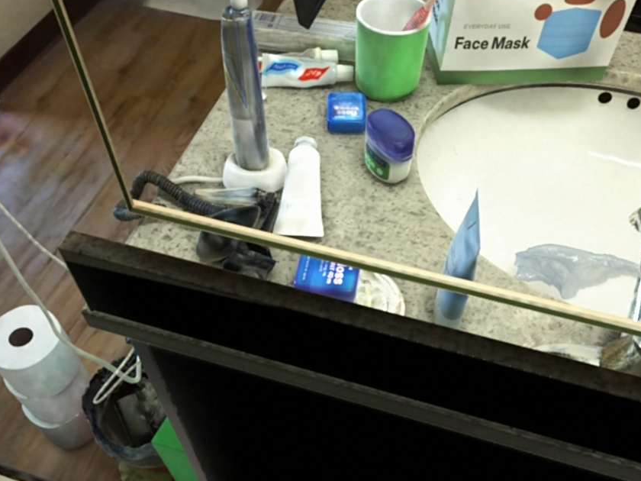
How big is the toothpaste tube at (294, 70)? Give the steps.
Actual size ≈ 8.3 cm
Edges: (261, 70), (336, 71)
Size in pixels = √((336 - 261)² + (71 - 70)²) = 75 px
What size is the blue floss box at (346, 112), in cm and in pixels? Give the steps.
Actual size ≈ 4.0 cm
Edges: (327, 112), (366, 112)
Size in pixels = 366 - 327 = 39 px
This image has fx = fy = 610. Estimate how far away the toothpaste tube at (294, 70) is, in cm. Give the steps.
Distance = focal length × actual size / size in pixels = 610 × 8.3 / 75 = 67.5 cm
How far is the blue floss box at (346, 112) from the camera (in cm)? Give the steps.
Distance = focal length × actual size / size in pixels = 610 × 4.0 / 39 = 62.6 cm
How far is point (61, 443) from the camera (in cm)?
128.5
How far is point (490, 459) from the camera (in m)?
0.504
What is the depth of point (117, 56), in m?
2.165
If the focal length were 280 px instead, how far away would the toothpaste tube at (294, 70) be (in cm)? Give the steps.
Distance = focal length × actual size / size in pixels = 280 × 8.3 / 75 = 31.0 cm
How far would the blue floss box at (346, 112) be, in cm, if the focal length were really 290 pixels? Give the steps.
Distance = focal length × actual size / size in pixels = 290 × 4.0 / 39 = 29.7 cm
